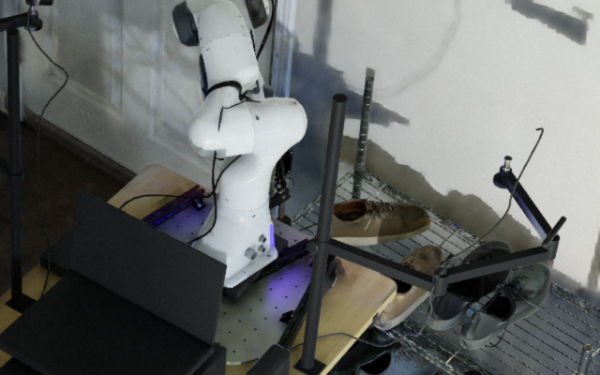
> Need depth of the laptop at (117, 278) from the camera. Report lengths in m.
about 3.76 meters
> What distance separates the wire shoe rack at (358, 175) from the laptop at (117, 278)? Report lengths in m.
about 1.11 meters
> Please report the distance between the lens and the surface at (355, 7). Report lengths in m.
about 4.45 meters
